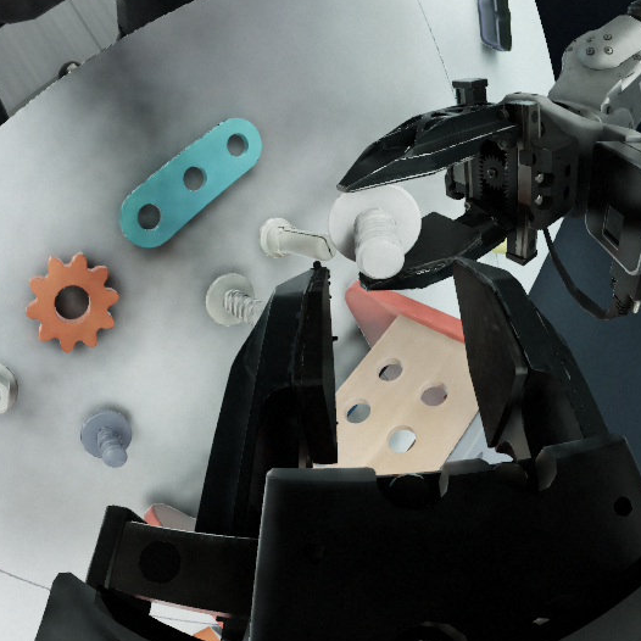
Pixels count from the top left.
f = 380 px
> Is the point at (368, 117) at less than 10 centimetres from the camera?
no
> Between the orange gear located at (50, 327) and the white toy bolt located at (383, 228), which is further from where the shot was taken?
the orange gear
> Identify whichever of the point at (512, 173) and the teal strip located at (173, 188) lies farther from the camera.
the teal strip located at (173, 188)
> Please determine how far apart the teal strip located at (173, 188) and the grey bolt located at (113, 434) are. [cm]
14.7 centimetres
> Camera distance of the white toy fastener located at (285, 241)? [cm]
23.7 centimetres
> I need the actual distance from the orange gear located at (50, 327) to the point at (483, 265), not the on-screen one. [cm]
20.4 centimetres
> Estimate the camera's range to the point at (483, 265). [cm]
8.9 centimetres
